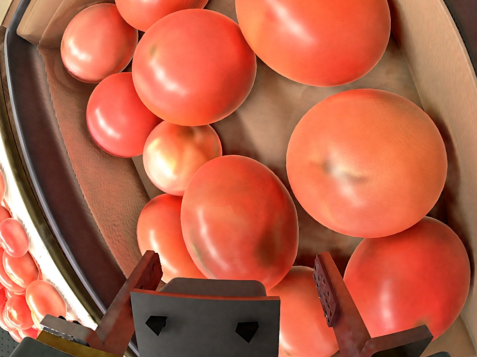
Compared with the jaws, the surface at <360, 39> is off to the right.
The fingertips will meet the surface at <247, 25> after a gripper-frame move of 0 in to the right, 5 in up and 1 in forward.
Seen from the hand camera, aiming at the surface at <360, 39> calls for a shift up.
